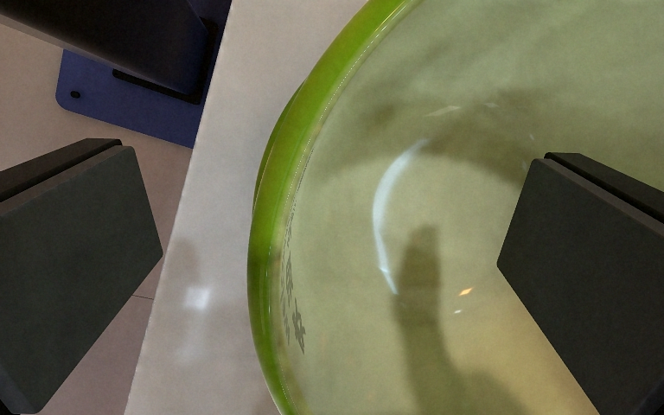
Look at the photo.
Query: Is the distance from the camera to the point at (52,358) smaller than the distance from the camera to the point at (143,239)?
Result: Yes
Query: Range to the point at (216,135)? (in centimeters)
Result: Roughly 13.3 cm
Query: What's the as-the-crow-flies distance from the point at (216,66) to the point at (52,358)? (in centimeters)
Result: Roughly 11.4 cm
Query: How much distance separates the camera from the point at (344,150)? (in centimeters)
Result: Roughly 9.2 cm
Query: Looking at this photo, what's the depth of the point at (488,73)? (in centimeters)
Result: Roughly 8.8 cm
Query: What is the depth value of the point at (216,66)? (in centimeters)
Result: Roughly 12.7 cm
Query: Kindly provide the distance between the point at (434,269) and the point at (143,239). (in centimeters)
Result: Roughly 9.0 cm
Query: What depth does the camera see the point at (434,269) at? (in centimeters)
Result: Roughly 11.3 cm
